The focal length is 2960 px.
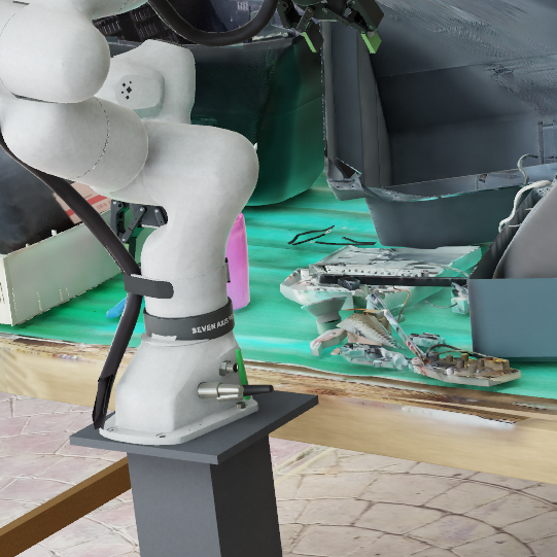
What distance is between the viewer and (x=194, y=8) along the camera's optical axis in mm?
5208

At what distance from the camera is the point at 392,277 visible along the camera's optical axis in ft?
14.06

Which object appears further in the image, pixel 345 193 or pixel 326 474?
pixel 326 474

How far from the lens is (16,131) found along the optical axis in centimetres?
363.8

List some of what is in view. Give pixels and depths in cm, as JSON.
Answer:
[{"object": "small circuit board", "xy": [467, 367], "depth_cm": 398.8}, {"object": "long thin grey strip", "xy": [374, 303], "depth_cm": 422.9}]

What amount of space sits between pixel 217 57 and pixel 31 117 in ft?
3.74

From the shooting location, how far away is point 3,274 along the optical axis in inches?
174.86

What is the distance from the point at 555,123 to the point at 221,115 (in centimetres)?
54.0

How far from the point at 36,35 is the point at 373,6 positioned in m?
0.62

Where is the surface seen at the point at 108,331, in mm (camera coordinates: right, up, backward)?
(-253, -78, -4408)

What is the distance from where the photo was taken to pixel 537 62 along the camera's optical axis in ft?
15.60

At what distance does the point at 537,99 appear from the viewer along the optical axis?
478.9 centimetres

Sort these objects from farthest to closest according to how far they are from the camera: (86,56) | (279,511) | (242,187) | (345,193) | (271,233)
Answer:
(279,511), (271,233), (345,193), (242,187), (86,56)

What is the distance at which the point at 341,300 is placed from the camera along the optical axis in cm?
424.8

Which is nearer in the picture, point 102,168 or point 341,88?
point 102,168

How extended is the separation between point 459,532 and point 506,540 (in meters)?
0.10

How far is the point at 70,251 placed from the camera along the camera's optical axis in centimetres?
452.8

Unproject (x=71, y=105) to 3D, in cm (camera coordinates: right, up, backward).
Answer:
(-25.3, 21.2, -363.0)
